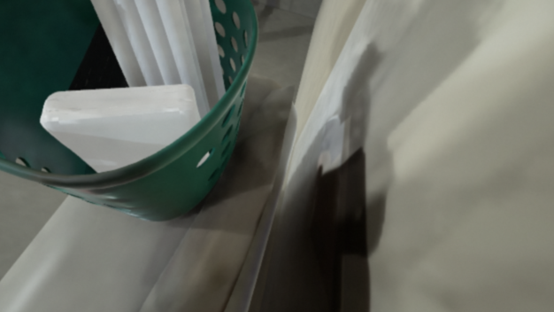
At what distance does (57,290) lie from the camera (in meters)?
0.149

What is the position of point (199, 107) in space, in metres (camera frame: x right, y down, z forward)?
(-0.058, -0.036, 0.172)

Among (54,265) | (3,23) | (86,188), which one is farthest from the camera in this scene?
(54,265)

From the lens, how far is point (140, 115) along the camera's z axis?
0.387 ft

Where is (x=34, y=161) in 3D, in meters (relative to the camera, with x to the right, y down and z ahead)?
(-0.149, 0.004, 0.142)

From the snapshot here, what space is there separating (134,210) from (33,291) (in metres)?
0.095

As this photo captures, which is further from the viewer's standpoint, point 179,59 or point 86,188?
point 179,59

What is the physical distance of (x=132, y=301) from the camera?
0.499 ft

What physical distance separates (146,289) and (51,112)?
12.1cm

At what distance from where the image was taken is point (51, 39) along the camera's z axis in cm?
17.2

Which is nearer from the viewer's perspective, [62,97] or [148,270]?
[62,97]

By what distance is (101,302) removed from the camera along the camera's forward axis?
0.150 m

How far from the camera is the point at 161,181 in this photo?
0.111m

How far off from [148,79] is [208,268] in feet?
0.406

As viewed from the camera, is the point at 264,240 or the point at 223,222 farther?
the point at 264,240

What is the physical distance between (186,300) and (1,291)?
131 millimetres

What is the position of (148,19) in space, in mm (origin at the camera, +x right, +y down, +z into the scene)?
(-64, -68, 115)

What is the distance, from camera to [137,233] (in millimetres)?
173

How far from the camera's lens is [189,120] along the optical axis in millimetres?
128

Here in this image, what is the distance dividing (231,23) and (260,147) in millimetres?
103

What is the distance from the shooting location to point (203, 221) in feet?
0.571

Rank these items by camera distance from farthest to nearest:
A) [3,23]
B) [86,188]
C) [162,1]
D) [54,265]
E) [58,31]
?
[58,31], [54,265], [3,23], [162,1], [86,188]

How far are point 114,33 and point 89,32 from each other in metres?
0.127
